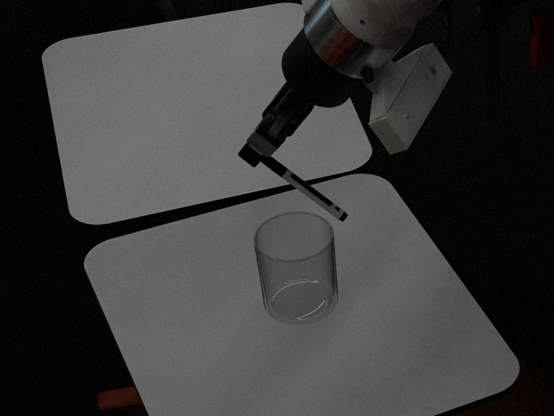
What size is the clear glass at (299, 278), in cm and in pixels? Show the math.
Real size ≈ 11.7 cm
Edge pixels: (290, 212), (306, 324)
Apparent size = √((306 − 290)² + (324 − 212)²) = 113 px
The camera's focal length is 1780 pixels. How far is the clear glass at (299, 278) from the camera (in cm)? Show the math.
Distance from the camera = focal length × real size / apparent size = 1780 × 11.7 / 113 = 184.3 cm
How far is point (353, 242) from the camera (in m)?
1.930
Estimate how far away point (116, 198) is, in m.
2.037
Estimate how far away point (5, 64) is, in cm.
351.1
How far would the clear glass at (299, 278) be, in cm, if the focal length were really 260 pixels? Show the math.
Distance from the camera = focal length × real size / apparent size = 260 × 11.7 / 113 = 26.9 cm
